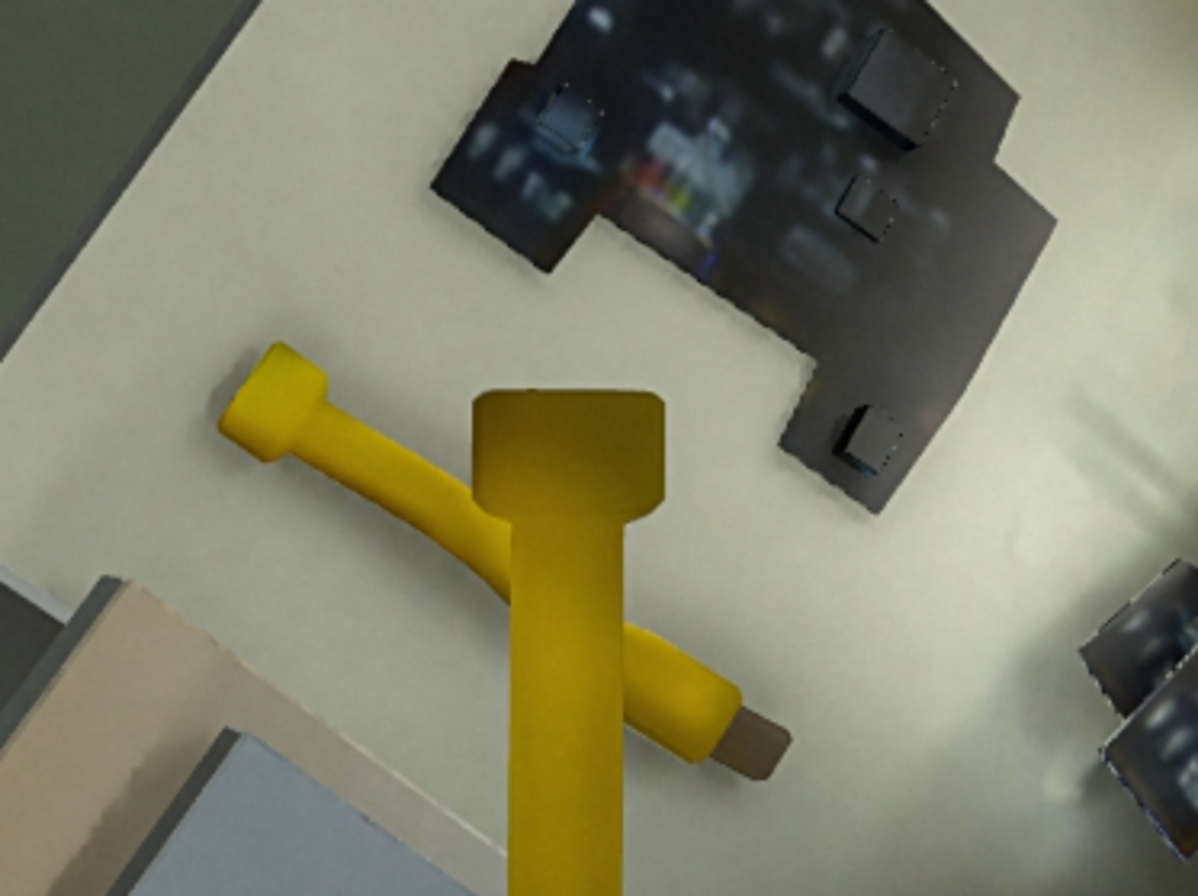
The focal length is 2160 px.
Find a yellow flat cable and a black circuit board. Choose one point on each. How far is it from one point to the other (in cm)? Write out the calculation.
Yellow flat cable: pixel (528, 457), depth ≈ 11.9 cm
Black circuit board: pixel (756, 152), depth ≈ 22.7 cm
Gap across the image ≈ 4.4 cm
Depth gap = 22.7 - 11.9 = 10.8 cm
Total distance = √(gap across the image² + depth gap²) = √(4.4² + 10.8²) = 11.7 cm
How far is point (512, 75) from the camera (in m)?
0.22
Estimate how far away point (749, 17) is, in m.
0.23
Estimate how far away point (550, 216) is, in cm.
22.0
